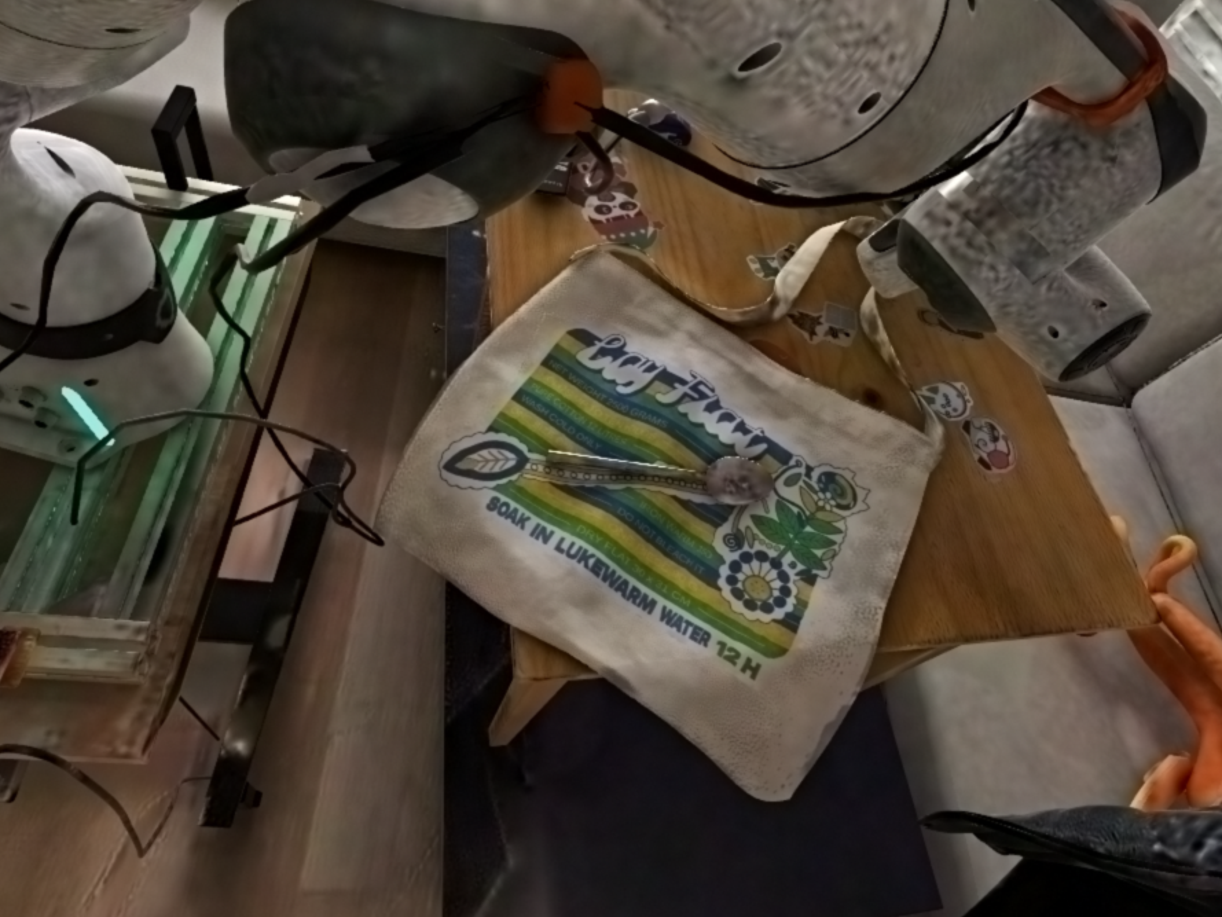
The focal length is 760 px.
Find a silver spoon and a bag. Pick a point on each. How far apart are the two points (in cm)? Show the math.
Silver spoon: at (726, 484), depth ≈ 55.2 cm
Bag: at (784, 627), depth ≈ 50.2 cm
Difference across the image ≈ 9.3 cm
Depth difference = 55.2 - 50.2 = 5.0 cm
Total distance = √(difference across the image² + depth difference²) = √(9.3² + 5.0²) = 10.6 cm
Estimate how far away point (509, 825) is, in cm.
86.0
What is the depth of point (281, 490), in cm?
145.2
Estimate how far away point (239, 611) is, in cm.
124.3
